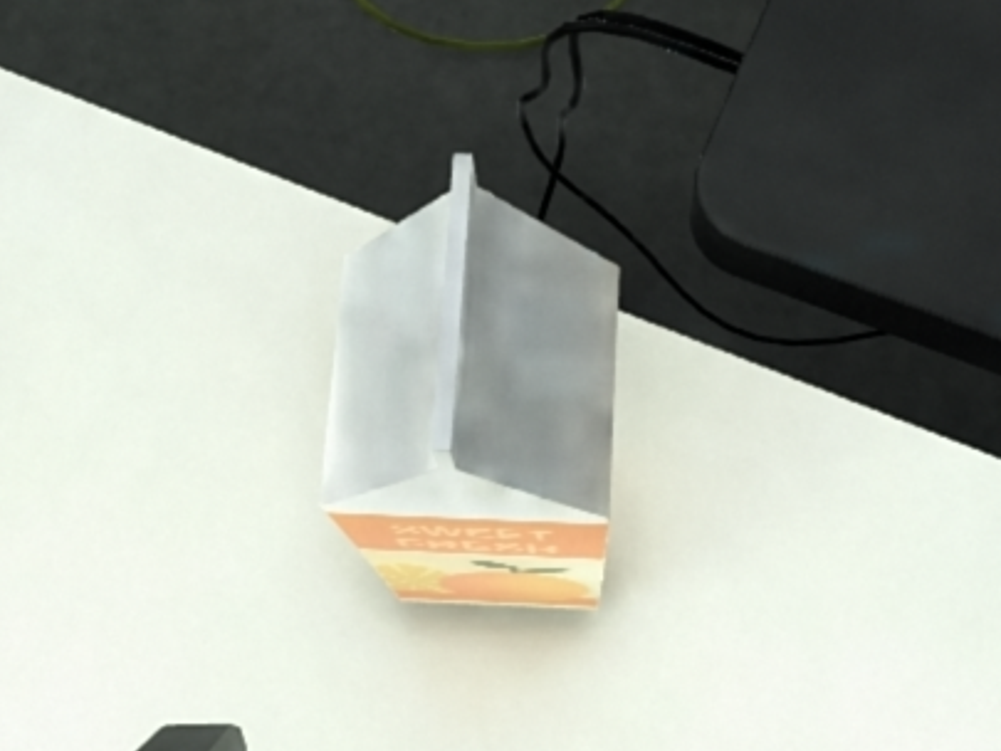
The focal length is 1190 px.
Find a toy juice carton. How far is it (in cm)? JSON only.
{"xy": [433, 339], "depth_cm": 14.6}
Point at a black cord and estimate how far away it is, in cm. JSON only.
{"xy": [683, 50], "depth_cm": 30.9}
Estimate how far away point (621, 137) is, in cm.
112.4
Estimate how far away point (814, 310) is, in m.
1.082
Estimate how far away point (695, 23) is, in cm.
115.0
